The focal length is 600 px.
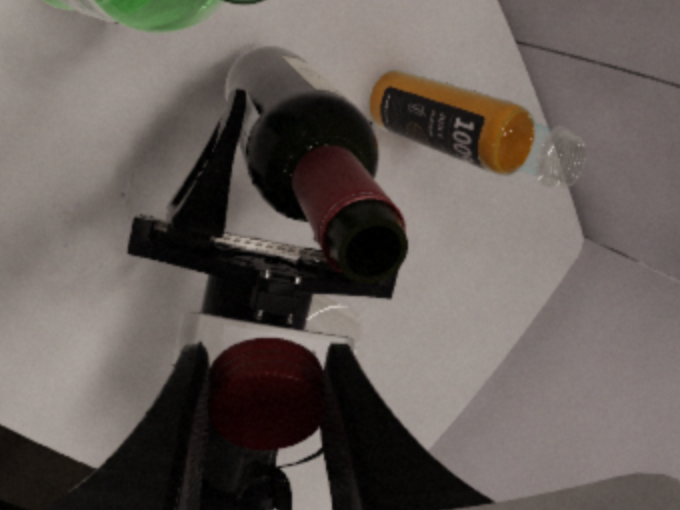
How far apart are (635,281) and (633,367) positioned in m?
0.13

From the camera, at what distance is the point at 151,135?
383 mm

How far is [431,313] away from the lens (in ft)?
2.21

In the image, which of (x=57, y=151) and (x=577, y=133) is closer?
(x=57, y=151)

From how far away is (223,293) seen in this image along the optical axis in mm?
293

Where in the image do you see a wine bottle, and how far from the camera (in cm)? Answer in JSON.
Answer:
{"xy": [333, 161], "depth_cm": 22.7}

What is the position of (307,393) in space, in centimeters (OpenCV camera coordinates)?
(-0.7, 3.3, 14.0)

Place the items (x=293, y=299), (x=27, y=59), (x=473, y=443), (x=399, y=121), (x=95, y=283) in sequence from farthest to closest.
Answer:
1. (x=473, y=443)
2. (x=399, y=121)
3. (x=95, y=283)
4. (x=27, y=59)
5. (x=293, y=299)

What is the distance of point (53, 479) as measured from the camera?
137.2 cm

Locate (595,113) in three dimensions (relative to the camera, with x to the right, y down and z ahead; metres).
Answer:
(0.274, -0.141, 0.587)

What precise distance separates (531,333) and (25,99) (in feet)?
2.42

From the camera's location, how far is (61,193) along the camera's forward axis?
360mm

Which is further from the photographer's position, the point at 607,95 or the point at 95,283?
the point at 607,95

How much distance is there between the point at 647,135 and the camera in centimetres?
55.0

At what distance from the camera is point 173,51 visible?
366 millimetres

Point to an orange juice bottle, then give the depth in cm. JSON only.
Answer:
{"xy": [451, 131], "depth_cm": 42.2}

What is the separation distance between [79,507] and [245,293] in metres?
0.20

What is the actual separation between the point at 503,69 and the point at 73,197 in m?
0.43

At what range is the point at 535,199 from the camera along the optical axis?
71.7cm
